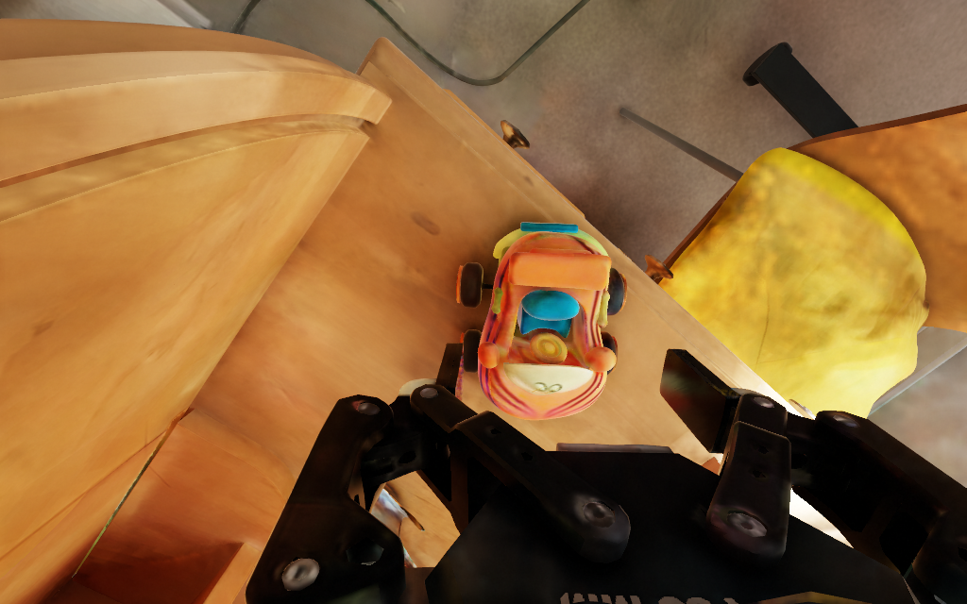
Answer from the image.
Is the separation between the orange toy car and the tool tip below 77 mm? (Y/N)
Y
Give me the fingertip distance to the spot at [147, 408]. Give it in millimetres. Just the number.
231
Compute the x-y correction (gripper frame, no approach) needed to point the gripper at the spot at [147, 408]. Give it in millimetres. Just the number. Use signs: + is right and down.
(-225, 48)
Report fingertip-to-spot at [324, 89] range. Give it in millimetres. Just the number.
143
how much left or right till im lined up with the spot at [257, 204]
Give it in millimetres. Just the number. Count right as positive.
-129
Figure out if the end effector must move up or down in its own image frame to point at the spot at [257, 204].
up
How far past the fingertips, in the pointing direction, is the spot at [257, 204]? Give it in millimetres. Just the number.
6
